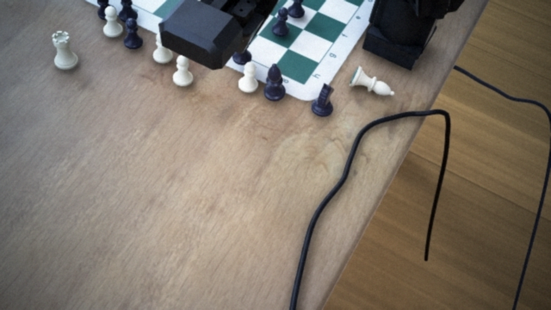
Query: How far from the camera would you say the white pawn @ <110, 30> is?
Result: About 0.62 meters.
Query: Is the dark blue bishop @ <279, 90> in front of the black cable @ <434, 207>, as seen from the camera?
Result: Yes.
Query: Which is further off, pixel <325, 199> or the dark blue pawn @ <279, 28>?
Result: The dark blue pawn @ <279, 28>.
